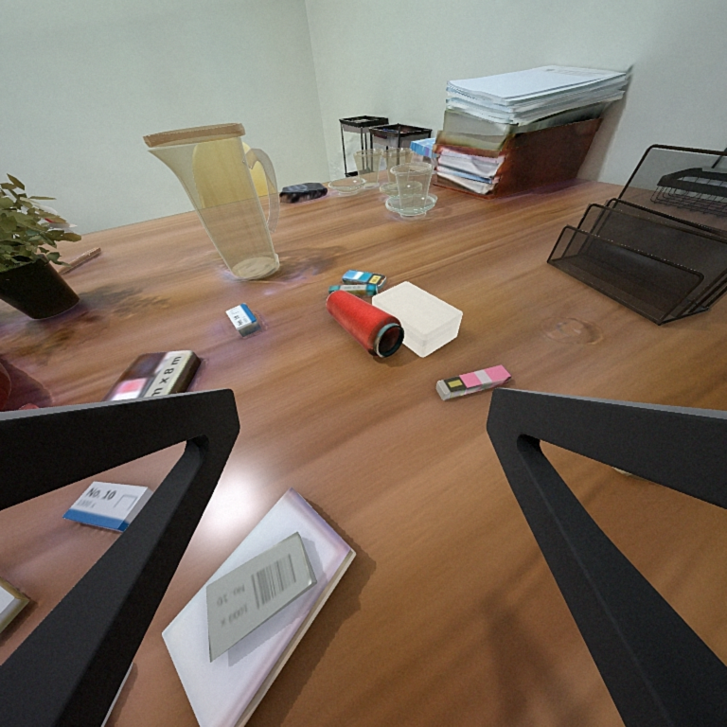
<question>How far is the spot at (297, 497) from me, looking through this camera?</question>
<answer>That's 18.0 centimetres.</answer>
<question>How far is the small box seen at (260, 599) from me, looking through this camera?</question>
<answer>That's 13.6 centimetres.</answer>
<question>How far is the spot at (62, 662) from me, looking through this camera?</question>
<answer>That's 3.6 centimetres.</answer>
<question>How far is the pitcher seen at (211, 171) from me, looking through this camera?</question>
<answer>That's 33.3 centimetres.</answer>
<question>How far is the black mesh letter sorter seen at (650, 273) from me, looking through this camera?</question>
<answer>That's 29.3 centimetres.</answer>
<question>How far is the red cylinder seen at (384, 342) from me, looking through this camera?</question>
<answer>That's 28.6 centimetres.</answer>
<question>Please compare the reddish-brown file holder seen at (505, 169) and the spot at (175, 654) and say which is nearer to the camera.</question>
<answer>The spot at (175, 654), by the look of it.</answer>
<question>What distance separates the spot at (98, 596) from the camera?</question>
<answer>The depth is 4.2 centimetres.</answer>
